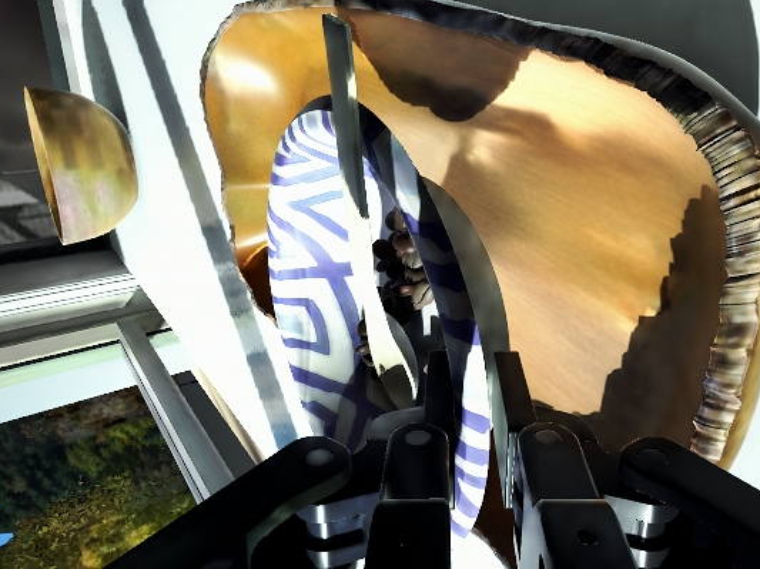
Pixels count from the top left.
how much the gripper must go left-right, up-down and front-back for touching the spoon?
1. 3.2 centimetres to the left, then 5.9 centimetres down, then 1.2 centimetres forward
2. 3.2 centimetres to the right, then 5.9 centimetres down, then 1.2 centimetres forward
3. 3.2 centimetres to the left, then 5.9 centimetres up, then 1.2 centimetres forward
4. 3.2 centimetres to the right, then 5.9 centimetres up, then 1.2 centimetres forward
3. 3.2 centimetres to the left, then 5.9 centimetres up, then 1.2 centimetres forward
